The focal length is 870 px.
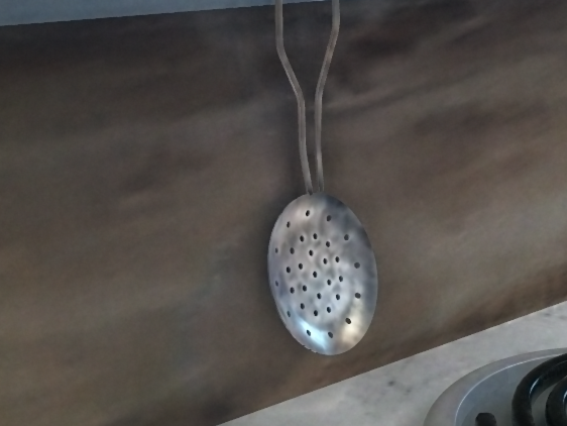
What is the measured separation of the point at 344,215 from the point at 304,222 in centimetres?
1.8

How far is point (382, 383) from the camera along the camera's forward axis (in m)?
0.315

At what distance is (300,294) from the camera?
0.277 meters

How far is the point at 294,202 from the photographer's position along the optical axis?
276 mm

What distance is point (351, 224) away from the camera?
296 millimetres

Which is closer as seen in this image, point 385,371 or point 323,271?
point 323,271

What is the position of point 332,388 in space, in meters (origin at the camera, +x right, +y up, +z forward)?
(0.018, -0.063, 0.313)

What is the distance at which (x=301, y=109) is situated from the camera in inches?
10.63

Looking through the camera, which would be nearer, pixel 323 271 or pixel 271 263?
pixel 271 263

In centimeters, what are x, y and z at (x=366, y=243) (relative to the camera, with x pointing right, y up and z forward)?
(2.9, -1.1, 29.9)

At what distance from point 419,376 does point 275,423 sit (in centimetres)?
6.0

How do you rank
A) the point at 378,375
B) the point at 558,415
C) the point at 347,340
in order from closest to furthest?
the point at 558,415 → the point at 347,340 → the point at 378,375

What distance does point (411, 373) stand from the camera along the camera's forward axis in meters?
0.322

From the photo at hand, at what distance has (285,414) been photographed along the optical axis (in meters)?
0.296

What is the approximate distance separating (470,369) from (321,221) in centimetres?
8.5

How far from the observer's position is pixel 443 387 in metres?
0.310

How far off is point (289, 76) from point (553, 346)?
0.157 meters

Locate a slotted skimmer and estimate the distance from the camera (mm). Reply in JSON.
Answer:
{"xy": [278, 240], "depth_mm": 272}
